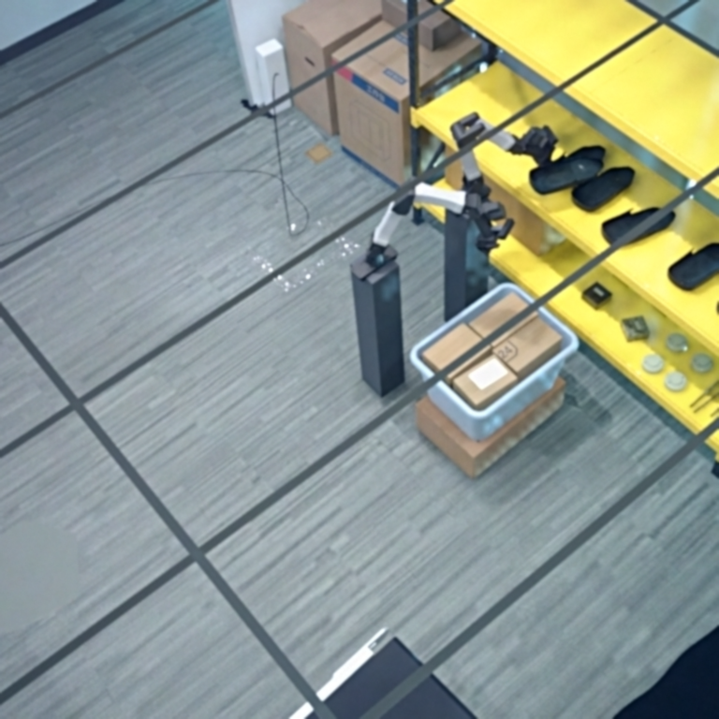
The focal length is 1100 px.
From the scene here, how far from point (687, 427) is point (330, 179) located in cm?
223.1

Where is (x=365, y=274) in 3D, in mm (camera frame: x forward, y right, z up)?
(4267, 24, 330)

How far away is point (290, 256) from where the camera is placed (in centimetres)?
545.7

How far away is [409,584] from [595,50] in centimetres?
218.6

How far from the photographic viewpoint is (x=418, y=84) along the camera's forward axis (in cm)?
477.5

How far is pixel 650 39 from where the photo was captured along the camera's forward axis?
4.011m

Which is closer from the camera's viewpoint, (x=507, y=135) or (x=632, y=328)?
(x=507, y=135)

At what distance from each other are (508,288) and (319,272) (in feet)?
3.725

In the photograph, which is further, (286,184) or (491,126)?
(286,184)

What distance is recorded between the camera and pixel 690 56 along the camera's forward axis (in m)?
3.948

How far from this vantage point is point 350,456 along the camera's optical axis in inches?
188.46

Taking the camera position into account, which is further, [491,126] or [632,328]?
[632,328]

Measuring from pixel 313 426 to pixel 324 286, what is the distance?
79.2 centimetres

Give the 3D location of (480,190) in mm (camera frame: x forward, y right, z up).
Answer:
(4482, 496, 691)

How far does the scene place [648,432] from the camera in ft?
15.635

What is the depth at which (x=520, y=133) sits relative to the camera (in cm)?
477.8

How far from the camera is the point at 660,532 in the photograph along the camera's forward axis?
4495 mm
